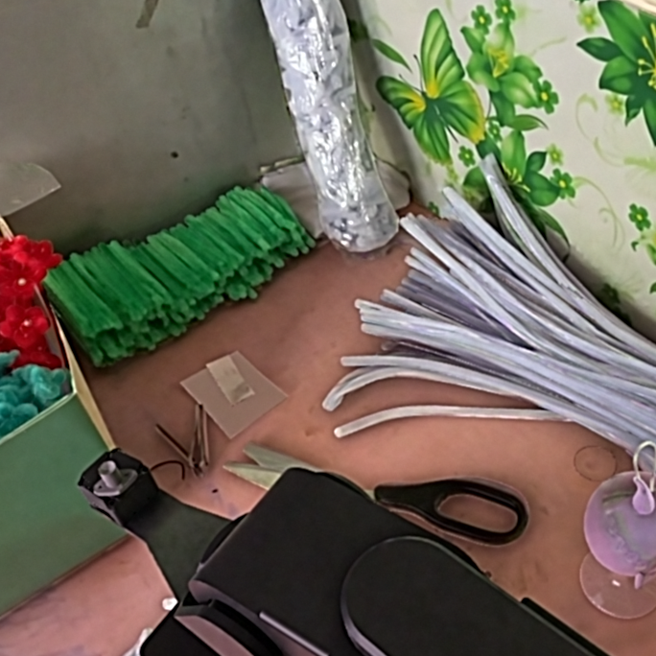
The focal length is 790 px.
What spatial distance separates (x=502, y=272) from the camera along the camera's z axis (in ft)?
1.999

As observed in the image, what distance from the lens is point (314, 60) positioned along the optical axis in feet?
2.179

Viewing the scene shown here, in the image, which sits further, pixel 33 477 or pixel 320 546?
pixel 33 477

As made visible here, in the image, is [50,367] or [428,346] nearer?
[50,367]

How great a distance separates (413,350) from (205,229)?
0.228 meters

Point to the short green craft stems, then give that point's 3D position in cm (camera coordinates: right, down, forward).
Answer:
[112, 300], at (-17.4, -2.2, 67.6)

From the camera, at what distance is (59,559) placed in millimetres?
531

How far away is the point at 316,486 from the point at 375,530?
0.102 feet

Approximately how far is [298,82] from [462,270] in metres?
0.218

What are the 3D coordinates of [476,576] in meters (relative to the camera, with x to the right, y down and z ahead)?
(0.049, 0.082, 0.258)

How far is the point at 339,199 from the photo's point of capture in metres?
0.688

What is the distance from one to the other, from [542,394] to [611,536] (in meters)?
0.163

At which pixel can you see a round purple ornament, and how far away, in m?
(628, 543), 0.403 m

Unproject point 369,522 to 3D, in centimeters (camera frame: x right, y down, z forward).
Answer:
(1.6, 7.2, 29.3)

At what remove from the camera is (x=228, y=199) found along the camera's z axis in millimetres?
759

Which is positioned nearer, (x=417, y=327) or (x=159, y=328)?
(x=417, y=327)

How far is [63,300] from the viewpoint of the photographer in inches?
26.44

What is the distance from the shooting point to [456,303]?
648mm

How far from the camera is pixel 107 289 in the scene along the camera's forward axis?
0.674 metres
